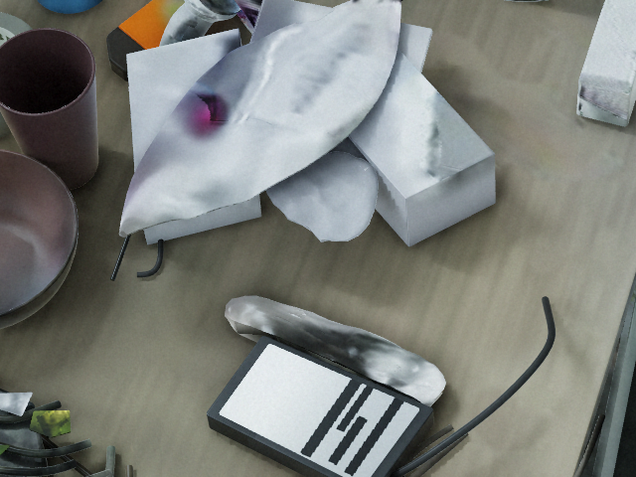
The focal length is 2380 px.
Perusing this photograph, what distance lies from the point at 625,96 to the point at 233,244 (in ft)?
1.160

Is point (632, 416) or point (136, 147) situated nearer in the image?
point (136, 147)

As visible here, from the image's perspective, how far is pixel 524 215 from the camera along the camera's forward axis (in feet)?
6.566

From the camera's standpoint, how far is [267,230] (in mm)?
2011

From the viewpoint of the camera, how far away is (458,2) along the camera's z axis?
2.130m

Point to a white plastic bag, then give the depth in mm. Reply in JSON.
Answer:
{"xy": [216, 137], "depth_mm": 1963}

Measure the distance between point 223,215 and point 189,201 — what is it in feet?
0.273

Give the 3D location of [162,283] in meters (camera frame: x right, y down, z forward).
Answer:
(-0.130, 0.038, 1.988)

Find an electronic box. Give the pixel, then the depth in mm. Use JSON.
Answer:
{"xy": [357, 438], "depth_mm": 1869}

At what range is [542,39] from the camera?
6.894 feet

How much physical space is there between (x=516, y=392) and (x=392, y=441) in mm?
105

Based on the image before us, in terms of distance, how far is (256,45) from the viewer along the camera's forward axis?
201.3cm

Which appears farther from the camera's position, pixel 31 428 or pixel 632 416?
pixel 632 416

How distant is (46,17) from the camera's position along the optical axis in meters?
2.153

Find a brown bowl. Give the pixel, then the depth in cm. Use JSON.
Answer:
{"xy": [14, 250], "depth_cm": 201.2}

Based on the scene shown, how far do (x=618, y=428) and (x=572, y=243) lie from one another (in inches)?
25.66

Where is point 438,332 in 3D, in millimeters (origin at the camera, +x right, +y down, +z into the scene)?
(99, 77, 1944)

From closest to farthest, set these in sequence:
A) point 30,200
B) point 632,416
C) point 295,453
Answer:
1. point 295,453
2. point 30,200
3. point 632,416

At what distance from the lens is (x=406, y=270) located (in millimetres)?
1979

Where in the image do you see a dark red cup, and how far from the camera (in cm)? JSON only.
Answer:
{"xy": [60, 85], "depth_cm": 202.3}

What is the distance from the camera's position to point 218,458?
6.215 feet
